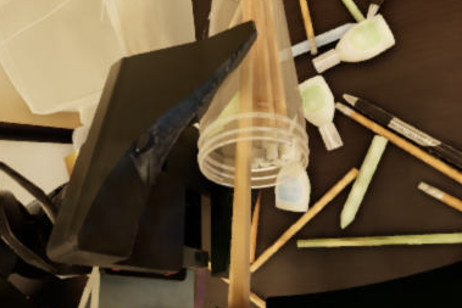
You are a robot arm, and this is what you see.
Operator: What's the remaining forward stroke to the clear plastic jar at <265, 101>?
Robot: About 0.044 m.
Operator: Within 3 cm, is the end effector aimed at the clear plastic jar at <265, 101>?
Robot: No.
